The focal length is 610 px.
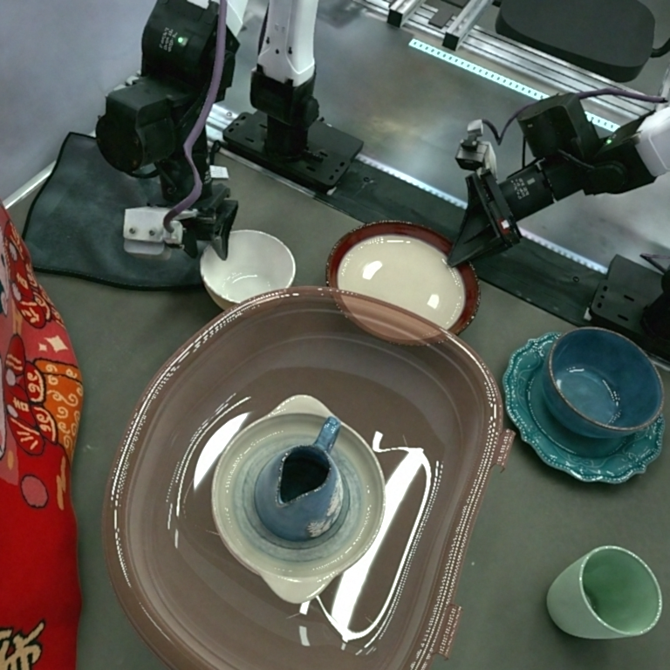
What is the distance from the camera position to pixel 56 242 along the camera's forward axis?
82.3cm

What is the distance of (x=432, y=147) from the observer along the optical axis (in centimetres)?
102.7

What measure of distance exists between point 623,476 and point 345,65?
0.841 metres

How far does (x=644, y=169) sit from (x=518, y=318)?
255 millimetres

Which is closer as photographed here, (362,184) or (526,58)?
(362,184)

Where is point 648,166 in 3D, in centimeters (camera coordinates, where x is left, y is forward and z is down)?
(-35.1, 68.0, -18.9)

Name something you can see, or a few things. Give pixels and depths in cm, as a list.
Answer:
- cream plate [235, 504]: 65.5 cm
- blue jug [295, 475]: 67.5 cm
- blue bowl [603, 366]: 79.4 cm
- green cup [611, 600]: 63.2 cm

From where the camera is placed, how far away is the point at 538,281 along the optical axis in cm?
89.5

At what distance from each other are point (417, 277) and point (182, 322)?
0.315 metres

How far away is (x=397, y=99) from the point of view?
1.087 metres

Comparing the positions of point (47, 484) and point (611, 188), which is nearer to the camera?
point (47, 484)

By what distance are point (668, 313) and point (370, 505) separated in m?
0.470

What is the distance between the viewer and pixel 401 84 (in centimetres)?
111.2

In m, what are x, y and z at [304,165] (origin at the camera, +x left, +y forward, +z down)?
(0.046, 0.929, -0.260)

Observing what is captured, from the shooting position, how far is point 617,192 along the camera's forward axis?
28.39 inches

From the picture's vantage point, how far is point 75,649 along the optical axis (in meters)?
0.573

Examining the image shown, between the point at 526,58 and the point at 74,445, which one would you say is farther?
the point at 526,58

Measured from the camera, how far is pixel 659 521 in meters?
0.720
